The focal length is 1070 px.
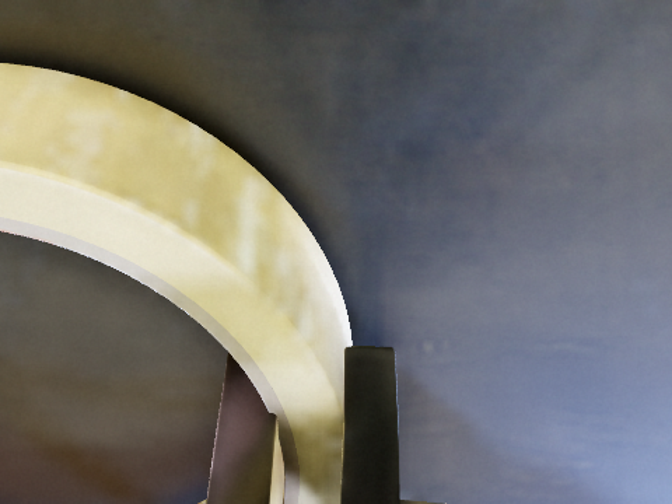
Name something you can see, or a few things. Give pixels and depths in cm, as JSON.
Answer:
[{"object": "pale tape roll", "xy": [244, 287], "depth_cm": 12.2}]

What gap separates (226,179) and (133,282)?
30mm

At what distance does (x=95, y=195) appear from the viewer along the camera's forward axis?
0.380 ft

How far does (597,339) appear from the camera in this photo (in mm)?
158

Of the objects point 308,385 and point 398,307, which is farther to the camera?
point 398,307

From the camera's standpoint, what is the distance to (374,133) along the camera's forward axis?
0.459 feet

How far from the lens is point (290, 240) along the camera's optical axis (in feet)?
0.451

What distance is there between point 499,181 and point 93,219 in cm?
5.5

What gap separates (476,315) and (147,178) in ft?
0.188

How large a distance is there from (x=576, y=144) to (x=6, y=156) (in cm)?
7.2

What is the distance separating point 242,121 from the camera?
139 millimetres

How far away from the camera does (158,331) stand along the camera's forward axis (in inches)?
6.27

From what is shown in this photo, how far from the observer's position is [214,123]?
0.140 meters

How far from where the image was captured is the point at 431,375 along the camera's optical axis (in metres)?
0.163

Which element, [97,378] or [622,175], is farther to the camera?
[97,378]

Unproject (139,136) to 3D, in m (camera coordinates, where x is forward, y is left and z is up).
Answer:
(0.128, 0.023, 0.014)

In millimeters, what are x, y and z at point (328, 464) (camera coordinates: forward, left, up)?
(138, 1, -27)
